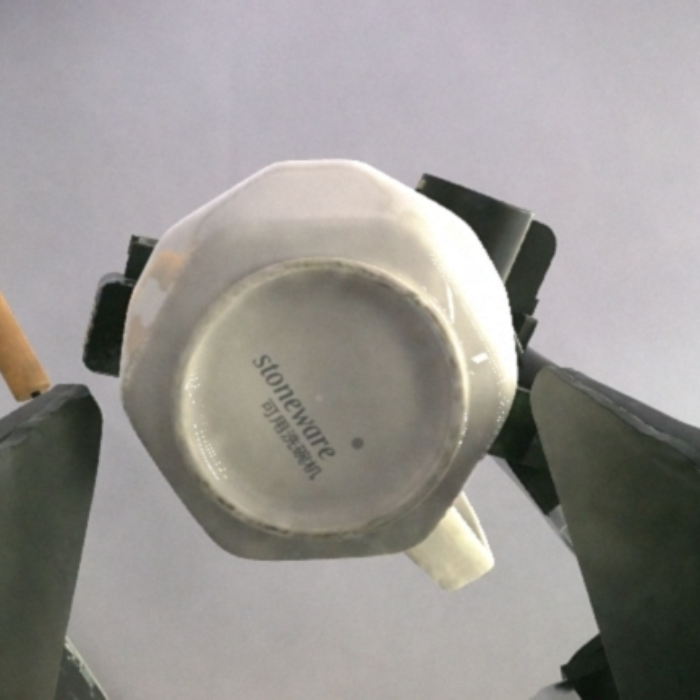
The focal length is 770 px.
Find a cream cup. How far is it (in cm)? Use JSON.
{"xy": [318, 311], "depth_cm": 12.4}
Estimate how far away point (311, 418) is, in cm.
12.8
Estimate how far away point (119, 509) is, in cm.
79.9
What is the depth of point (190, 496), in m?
0.128
